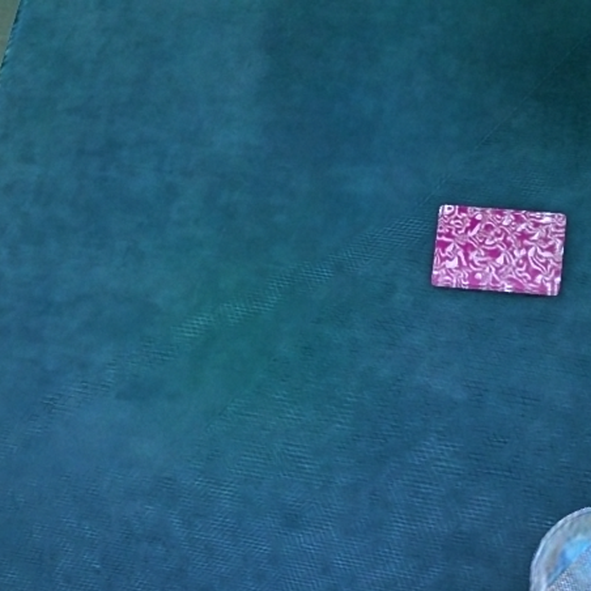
the pink patterned rectangle located at (536, 262)_width = 0.2 feet.
the pink patterned rectangle located at (536, 262) max extent = 0.3 feet.
